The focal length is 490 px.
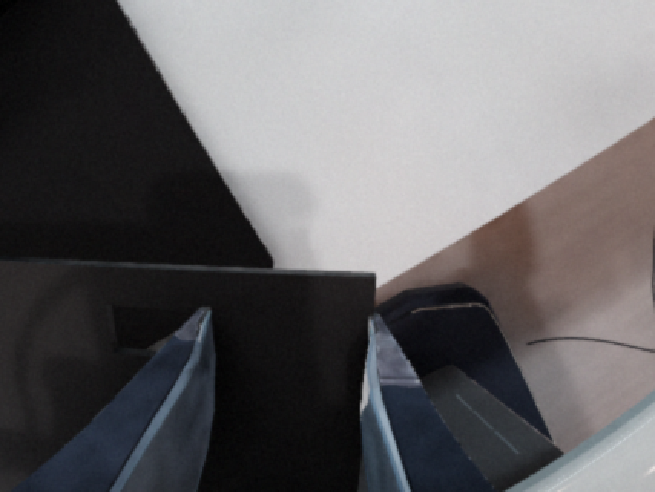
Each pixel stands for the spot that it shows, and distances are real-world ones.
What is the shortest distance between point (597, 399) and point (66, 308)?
48.51 inches

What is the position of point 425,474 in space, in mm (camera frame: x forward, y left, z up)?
(68, -15, -35)

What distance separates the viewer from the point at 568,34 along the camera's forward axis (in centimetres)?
24.9

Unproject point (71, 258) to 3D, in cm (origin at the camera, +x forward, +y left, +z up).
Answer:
(24.7, 14.2, -0.6)

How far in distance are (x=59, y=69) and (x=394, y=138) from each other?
0.636 feet

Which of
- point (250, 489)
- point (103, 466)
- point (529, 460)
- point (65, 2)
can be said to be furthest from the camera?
point (529, 460)

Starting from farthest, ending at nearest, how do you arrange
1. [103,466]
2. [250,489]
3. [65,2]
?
[65,2], [250,489], [103,466]

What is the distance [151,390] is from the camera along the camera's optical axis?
0.082m

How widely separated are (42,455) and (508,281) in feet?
3.317

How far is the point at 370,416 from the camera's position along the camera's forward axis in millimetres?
87

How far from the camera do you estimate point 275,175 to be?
25.9 cm

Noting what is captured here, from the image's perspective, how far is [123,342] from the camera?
0.251 meters

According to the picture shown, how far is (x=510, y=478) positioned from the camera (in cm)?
48.8

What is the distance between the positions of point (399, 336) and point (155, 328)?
2.246 ft

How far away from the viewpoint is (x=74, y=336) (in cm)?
11.1

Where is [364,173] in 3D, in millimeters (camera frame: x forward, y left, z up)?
(258, -20, 38)

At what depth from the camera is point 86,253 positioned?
247mm

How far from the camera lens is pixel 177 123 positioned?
240 millimetres

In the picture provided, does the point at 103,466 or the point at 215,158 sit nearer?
the point at 103,466

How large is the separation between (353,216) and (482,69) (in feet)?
0.363

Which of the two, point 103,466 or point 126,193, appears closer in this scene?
point 103,466

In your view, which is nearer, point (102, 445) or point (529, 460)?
point (102, 445)
